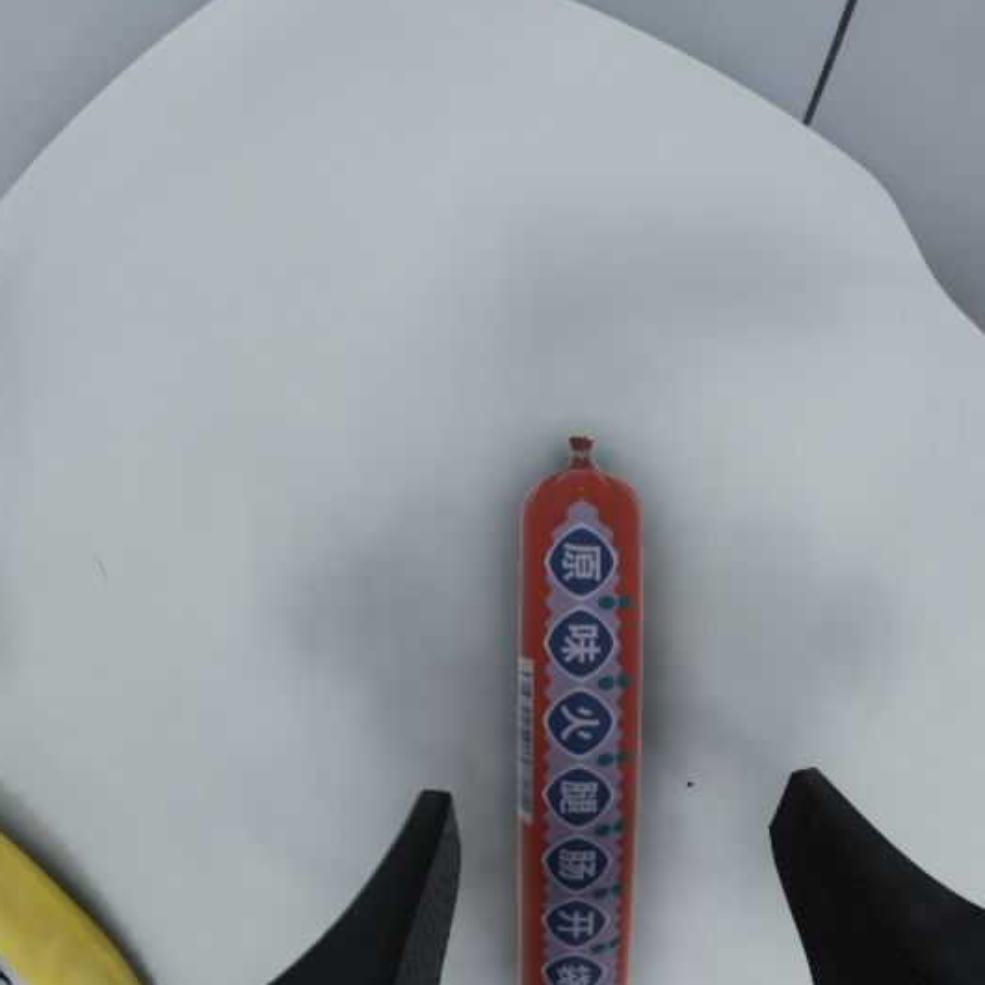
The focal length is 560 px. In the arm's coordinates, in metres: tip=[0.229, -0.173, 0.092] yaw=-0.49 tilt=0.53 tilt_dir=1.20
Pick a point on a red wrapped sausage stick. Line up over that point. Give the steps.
Red wrapped sausage stick: pixel (577, 547)
Spot straight below the gripper: (621, 802)
Error right in the image: about -0.009 m
Error up in the image: about 0.057 m
Image right, in the arm's axes = (cos(yaw), sin(yaw)) = (cos(-0.49), sin(-0.49)) = (0.882, -0.471)
Image up, in the arm's axes = (-sin(yaw), cos(yaw)) = (0.471, 0.882)
Move = error right * image right + error up * image up = -0.009 * (0.882, -0.471) + 0.057 * (0.471, 0.882) = (0.019, 0.055) m
Target = tip + move = (0.229, -0.173) + (0.019, 0.055) = (0.248, -0.118) m
Length of the move = sqrt(0.019^2 + 0.055^2) = 0.058 m
Already lined up (within 0.02 m)? 0.058 >= 0.02, so no
